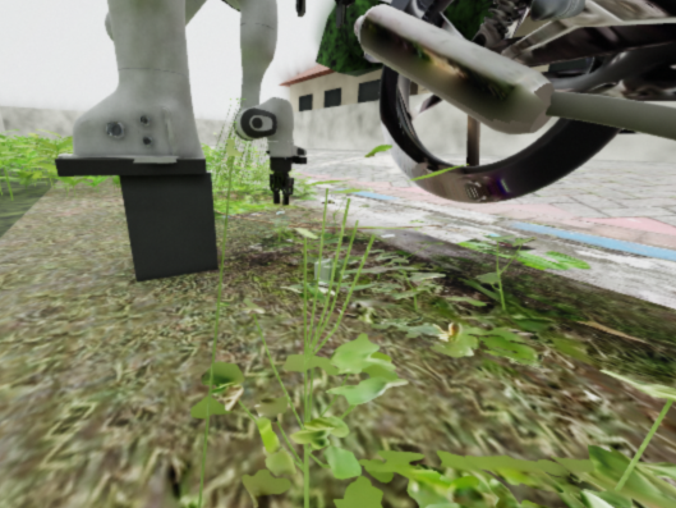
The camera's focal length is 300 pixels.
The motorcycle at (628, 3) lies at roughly 15 inches from the camera.
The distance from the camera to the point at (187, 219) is 20 inches.
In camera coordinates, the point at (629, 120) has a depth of 16 inches.
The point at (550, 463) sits 10 inches from the camera.
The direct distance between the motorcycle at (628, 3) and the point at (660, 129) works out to 6 inches.
